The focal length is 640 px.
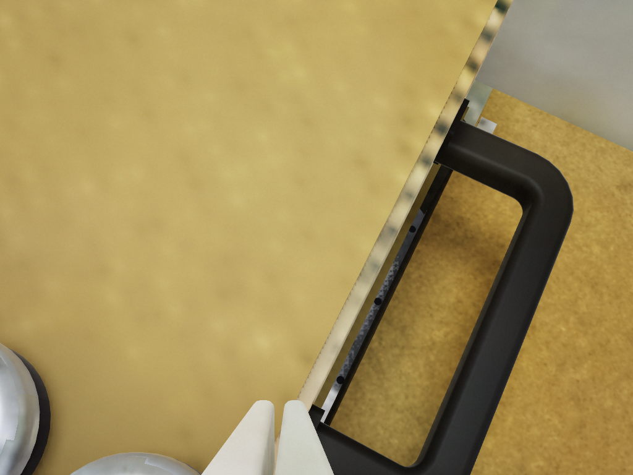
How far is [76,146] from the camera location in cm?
30.3

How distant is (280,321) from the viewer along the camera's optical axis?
0.918 feet

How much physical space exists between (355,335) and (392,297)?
0.045 meters

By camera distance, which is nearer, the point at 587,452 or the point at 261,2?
the point at 261,2

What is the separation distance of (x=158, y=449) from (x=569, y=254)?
1.252ft

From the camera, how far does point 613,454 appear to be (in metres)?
0.472

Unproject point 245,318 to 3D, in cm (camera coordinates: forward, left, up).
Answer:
(28.0, 3.1, -3.5)

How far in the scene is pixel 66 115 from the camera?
0.308m

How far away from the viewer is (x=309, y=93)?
31.8 cm

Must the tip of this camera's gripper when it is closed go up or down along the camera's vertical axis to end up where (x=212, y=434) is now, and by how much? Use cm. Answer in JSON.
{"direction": "down", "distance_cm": 3.1}

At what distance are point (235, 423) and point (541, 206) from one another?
0.211m

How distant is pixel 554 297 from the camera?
20.03 inches

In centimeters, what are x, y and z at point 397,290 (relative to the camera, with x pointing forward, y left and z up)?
(50.4, -6.3, -4.2)

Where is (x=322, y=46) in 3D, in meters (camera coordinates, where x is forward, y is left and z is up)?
(0.327, -0.003, 0.097)

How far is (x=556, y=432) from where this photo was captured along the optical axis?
0.475 metres

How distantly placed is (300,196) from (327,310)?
55 millimetres

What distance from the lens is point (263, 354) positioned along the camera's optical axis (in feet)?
0.902

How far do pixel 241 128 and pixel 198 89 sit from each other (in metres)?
0.031

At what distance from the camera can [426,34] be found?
13.09 inches

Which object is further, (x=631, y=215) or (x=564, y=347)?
(x=631, y=215)

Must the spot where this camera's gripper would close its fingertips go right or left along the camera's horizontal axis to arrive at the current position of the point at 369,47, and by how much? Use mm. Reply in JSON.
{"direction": "right", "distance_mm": 37}

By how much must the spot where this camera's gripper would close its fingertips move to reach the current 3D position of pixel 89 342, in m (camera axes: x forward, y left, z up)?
(0.112, 0.087, 0.005)

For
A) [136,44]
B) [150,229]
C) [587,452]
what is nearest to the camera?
[150,229]

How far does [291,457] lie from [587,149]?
0.503 m

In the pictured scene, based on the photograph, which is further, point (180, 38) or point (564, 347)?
point (564, 347)

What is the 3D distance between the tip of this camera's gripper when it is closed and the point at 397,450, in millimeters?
329

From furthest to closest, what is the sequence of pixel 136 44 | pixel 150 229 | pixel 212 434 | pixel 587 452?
pixel 587 452 → pixel 136 44 → pixel 150 229 → pixel 212 434
